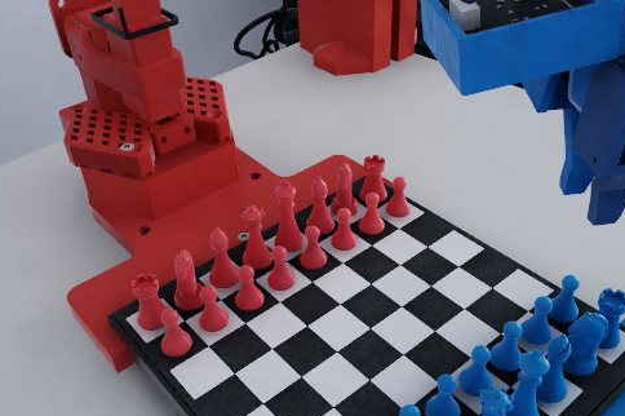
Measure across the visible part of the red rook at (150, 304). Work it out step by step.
Real size: about 2.7 cm
Endpoints: (145, 276), (155, 330)
Apparent size = sqrt((155 - 145)^2 + (330 - 276)^2) = 55 px
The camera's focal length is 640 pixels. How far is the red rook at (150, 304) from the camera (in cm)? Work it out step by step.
Depth = focal length * real size / apparent size = 640 * 2.7 / 55 = 31.4 cm
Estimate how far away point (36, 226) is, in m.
0.417
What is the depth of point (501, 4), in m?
0.182
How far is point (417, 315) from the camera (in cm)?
31.5
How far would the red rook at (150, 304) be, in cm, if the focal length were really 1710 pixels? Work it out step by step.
Depth = focal length * real size / apparent size = 1710 * 2.7 / 55 = 83.9 cm
